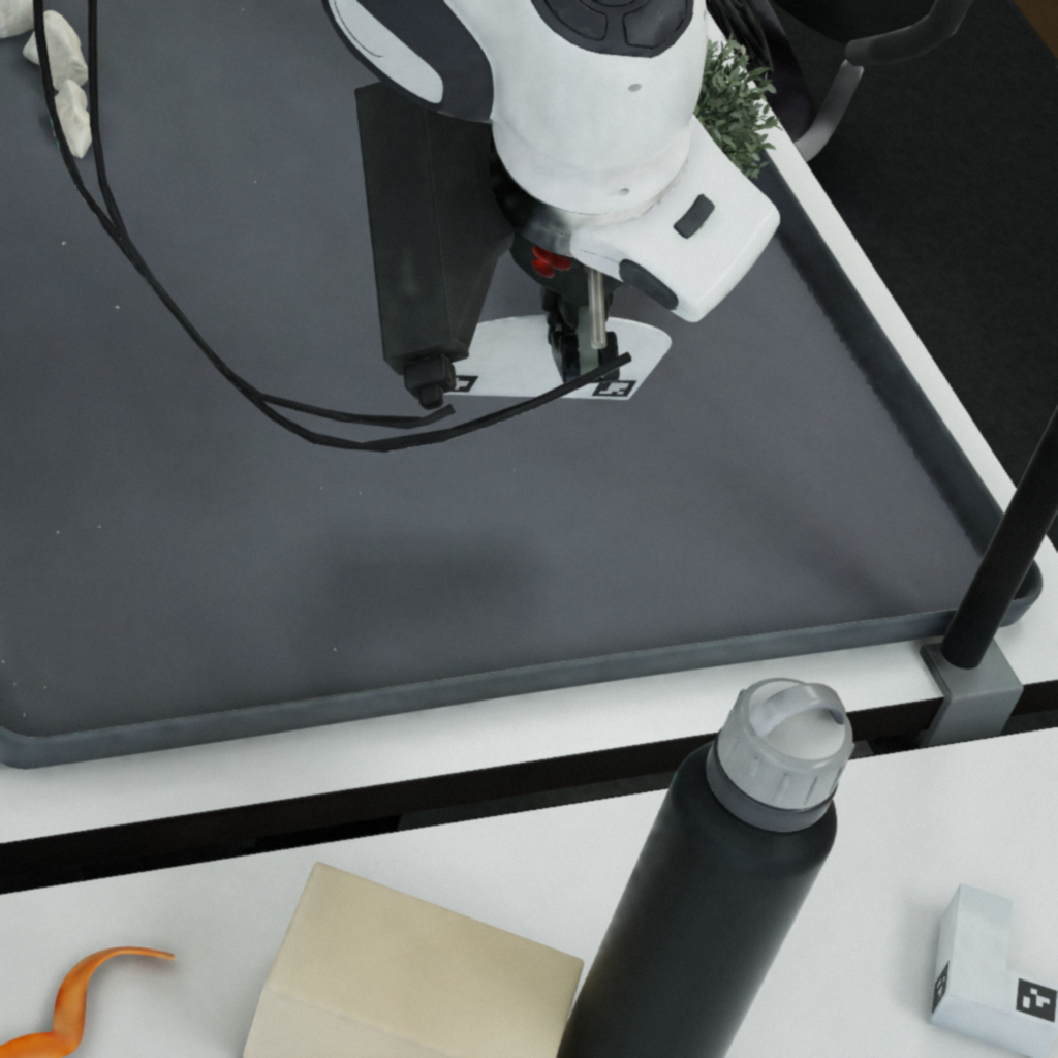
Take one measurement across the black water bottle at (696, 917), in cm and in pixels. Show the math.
Actual size ≈ 7.2 cm
Opposite edges: (625, 886), (777, 954)
Size in pixels = √((777 − 625)² + (954 − 886)²) = 167 px
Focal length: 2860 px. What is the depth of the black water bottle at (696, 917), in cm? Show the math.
Distance = focal length × actual size ÷ size in pixels = 2860 × 7.2 ÷ 167 = 123.3 cm
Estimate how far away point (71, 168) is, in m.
1.290
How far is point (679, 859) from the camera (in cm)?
118.4
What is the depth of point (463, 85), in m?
1.189
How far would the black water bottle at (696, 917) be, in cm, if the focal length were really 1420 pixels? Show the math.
Distance = focal length × actual size ÷ size in pixels = 1420 × 7.2 ÷ 167 = 61.2 cm
